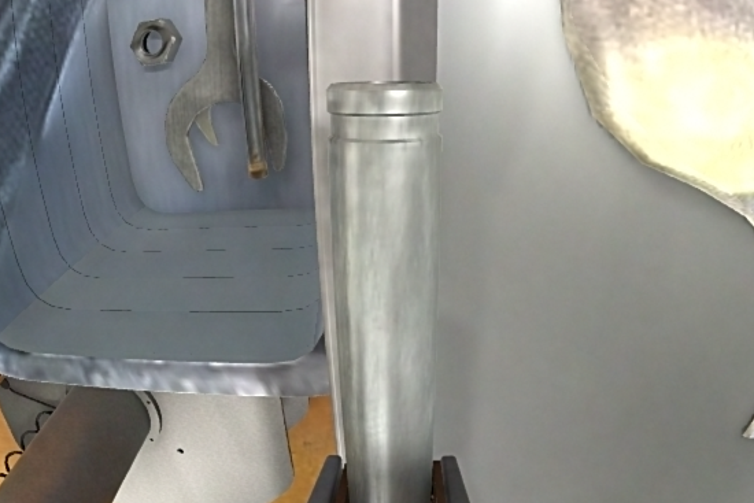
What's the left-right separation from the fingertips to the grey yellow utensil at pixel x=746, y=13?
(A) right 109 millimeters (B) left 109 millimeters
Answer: A
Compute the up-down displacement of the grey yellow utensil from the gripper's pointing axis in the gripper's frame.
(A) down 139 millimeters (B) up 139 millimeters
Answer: B
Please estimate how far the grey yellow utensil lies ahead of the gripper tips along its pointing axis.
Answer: 15 millimeters
